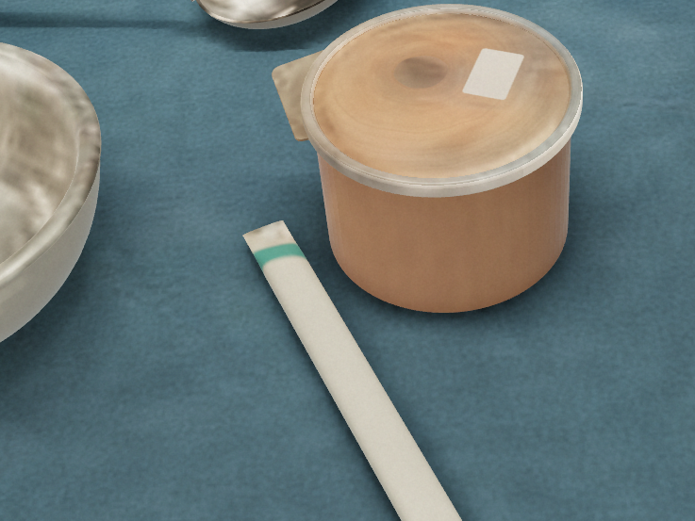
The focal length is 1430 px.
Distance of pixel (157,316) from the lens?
around 459 millimeters

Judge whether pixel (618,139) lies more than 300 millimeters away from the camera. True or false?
true

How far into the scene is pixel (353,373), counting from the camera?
around 423 millimeters

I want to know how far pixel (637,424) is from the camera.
around 414 millimeters

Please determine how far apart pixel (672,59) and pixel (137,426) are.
around 239 millimeters

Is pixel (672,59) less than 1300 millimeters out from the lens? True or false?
true

